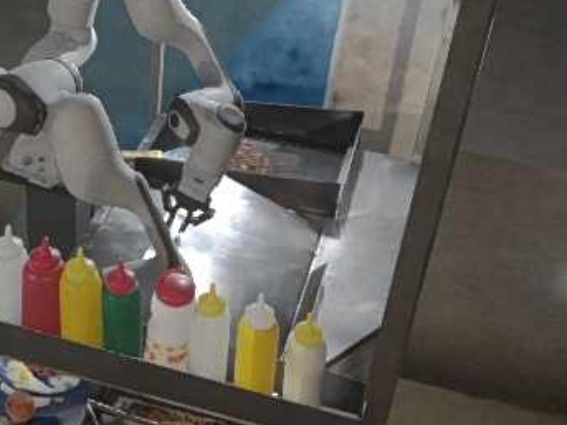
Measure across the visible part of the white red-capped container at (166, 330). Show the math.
Actual size: about 6.6 cm
Opposite edges: (147, 328), (189, 334)
Apparent size = sqrt((189 - 147)^2 + (334 - 328)^2) = 42 px
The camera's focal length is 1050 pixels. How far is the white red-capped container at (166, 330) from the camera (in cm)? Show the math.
Depth = focal length * actual size / apparent size = 1050 * 6.6 / 42 = 165.0 cm
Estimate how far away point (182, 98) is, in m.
2.195
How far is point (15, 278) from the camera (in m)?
1.643
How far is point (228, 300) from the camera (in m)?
2.303
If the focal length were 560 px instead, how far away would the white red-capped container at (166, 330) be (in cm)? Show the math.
Depth = focal length * actual size / apparent size = 560 * 6.6 / 42 = 88.0 cm
